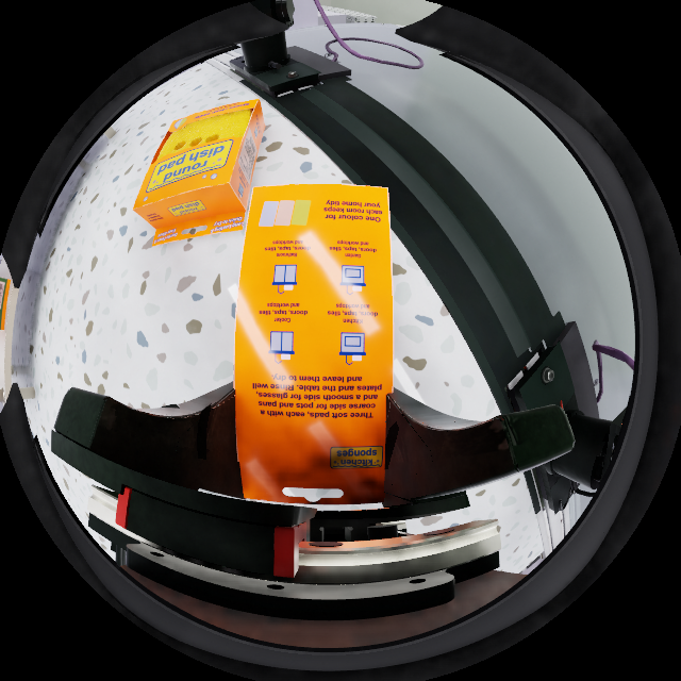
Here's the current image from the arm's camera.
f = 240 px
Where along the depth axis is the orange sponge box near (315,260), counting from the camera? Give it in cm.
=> ~10.4cm.
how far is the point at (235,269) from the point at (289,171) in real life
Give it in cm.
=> ~10.6cm.
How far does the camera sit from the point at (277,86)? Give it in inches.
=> ~6.6in.
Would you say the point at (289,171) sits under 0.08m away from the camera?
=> No.
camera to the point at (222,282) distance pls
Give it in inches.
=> ~6.8in.
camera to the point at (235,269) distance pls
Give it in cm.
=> ~17.3cm.
